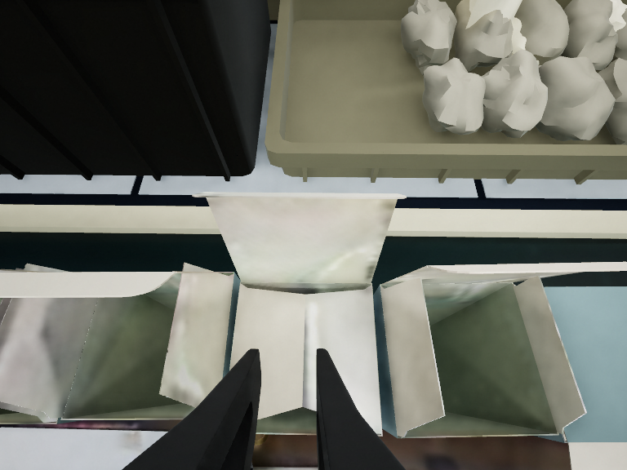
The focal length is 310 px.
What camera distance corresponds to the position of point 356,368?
0.144 meters

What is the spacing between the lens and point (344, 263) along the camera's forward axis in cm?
14.5

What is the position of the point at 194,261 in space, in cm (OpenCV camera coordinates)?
(-13.5, 3.0, 35.7)

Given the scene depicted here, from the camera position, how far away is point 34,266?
0.448 feet

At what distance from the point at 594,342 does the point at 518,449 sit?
185mm

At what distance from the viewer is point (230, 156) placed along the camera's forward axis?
35.7 centimetres

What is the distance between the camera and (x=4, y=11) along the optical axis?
0.221 meters

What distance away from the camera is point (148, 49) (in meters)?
0.245

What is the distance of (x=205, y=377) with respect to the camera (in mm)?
133

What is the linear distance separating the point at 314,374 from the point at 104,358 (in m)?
0.111

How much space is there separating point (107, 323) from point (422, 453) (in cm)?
26.6

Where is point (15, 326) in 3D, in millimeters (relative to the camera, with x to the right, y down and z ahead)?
(-120, 37, 127)

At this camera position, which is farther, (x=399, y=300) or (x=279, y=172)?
(x=279, y=172)

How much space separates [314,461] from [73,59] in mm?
382

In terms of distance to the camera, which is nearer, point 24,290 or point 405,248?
point 24,290

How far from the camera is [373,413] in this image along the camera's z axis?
13.6cm

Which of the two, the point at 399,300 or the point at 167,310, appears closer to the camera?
the point at 399,300

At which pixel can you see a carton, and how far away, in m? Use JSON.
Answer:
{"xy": [443, 331], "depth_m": 0.248}
